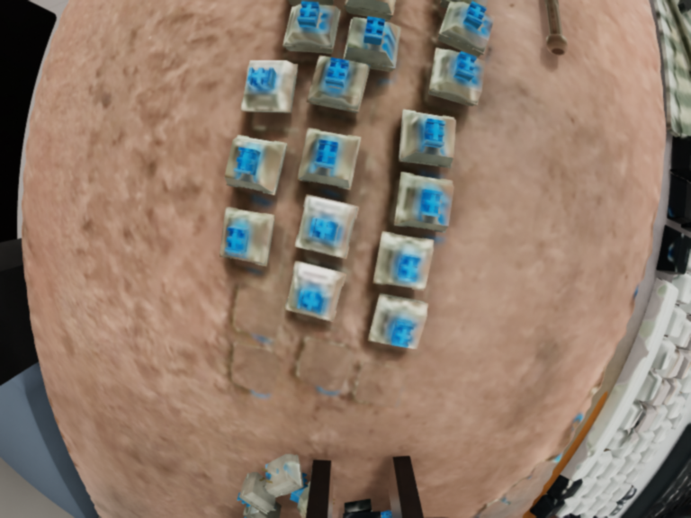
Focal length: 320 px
Not the pixel distance, the real one: how far is the switch at x=469, y=26 from the white keycap at x=667, y=294?
138 mm

depth check: pixel x=182, y=494 vs pixel x=264, y=11, which is farther
Pixel x=182, y=494

Compared with pixel x=172, y=377, is the switch at x=469, y=26 closer to the camera?
Yep

Which has the lower depth value, pixel x=577, y=166 or pixel x=376, y=26?
Pixel x=376, y=26

Let me know whether the white keycap at x=667, y=294 is farther from the camera than 36 mm.
Yep

How far into the scene is pixel x=389, y=248, counting from the camera?
82 mm

Compute the depth of pixel x=183, y=208 in camera coordinates.
91 mm

